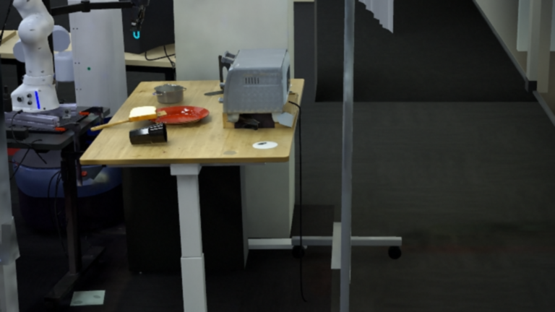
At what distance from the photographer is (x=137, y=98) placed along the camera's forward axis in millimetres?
4897

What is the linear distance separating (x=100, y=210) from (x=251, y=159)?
1727 mm

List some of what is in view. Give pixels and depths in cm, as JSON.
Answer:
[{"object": "silver pot", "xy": [175, 96], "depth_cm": 476.9}, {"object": "grey toaster oven", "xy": [261, 71], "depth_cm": 425.6}, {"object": "black cup", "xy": [146, 136], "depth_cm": 417.6}]

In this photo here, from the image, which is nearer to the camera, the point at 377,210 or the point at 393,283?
the point at 393,283

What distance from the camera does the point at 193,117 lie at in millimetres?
4552

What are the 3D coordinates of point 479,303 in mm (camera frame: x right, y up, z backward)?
(835, -611, -4714)

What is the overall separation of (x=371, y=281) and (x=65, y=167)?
4.596 ft

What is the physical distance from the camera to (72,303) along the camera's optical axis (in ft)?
15.650

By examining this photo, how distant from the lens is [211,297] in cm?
481.9

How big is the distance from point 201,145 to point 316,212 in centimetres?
174.8

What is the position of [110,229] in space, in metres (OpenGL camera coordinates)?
(-0.822, -0.361, -5.602)

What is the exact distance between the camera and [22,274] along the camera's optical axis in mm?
5087

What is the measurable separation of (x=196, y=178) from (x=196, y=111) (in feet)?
1.800

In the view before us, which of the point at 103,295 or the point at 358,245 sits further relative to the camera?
the point at 358,245

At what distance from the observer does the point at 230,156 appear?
4024 millimetres

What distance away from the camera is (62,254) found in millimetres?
5314

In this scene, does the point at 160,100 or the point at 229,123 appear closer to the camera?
the point at 229,123

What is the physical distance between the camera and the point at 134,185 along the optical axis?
496.4 cm
